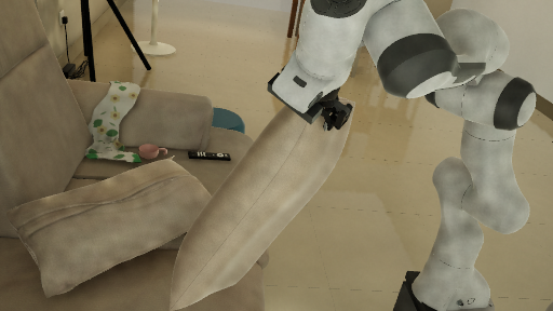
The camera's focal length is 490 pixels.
(1) What's the as-the-crow-flies distance from the remote control seen at column 191, row 154 to the floral cloth seen at column 111, row 105?
[A] 173 cm
[B] 58 cm
[C] 100 cm
[D] 34 cm
Solution: [D] 34 cm
(2) Can you measure the beige pillow seen at column 232, row 220 to the pink cup seen at column 152, row 151?
[A] 95 cm
[B] 45 cm
Solution: [A] 95 cm
(3) So how far away from us is the pink cup seen at column 152, row 151 in this picture?
[A] 85 cm
[B] 124 cm
[C] 59 cm
[D] 181 cm
Solution: [D] 181 cm
